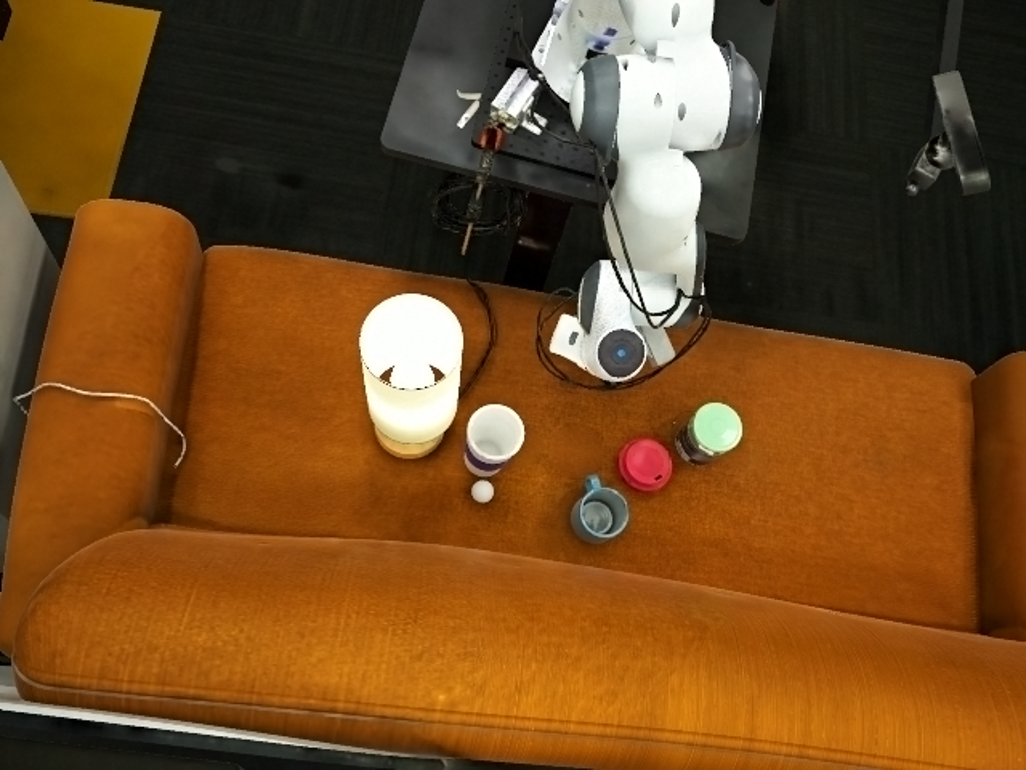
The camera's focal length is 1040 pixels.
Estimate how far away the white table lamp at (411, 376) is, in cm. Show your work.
Physical size ≈ 13.4 cm
Endpoints: (364, 376), (460, 376)
Size in pixels = 460 - 364 = 96 px
Depth = focal length * physical size / size in pixels = 1040 * 13.4 / 96 = 145.2 cm
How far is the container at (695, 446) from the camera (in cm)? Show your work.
Physical size ≈ 8.1 cm
Endpoints: (679, 426), (709, 463)
Size in pixels = sqrt((709 - 679)^2 + (463 - 426)^2) = 48 px
Depth = focal length * physical size / size in pixels = 1040 * 8.1 / 48 = 175.5 cm
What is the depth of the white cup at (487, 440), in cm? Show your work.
Physical size ≈ 9.3 cm
Endpoints: (464, 440), (524, 440)
Size in pixels = 524 - 464 = 60 px
Depth = focal length * physical size / size in pixels = 1040 * 9.3 / 60 = 161.2 cm
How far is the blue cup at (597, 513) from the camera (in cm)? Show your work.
Physical size ≈ 8.4 cm
Endpoints: (578, 499), (620, 531)
Size in pixels = sqrt((620 - 578)^2 + (531 - 499)^2) = 53 px
Depth = focal length * physical size / size in pixels = 1040 * 8.4 / 53 = 164.8 cm
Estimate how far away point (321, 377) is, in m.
1.79
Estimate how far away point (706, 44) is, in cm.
117.4
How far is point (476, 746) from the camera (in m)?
1.25
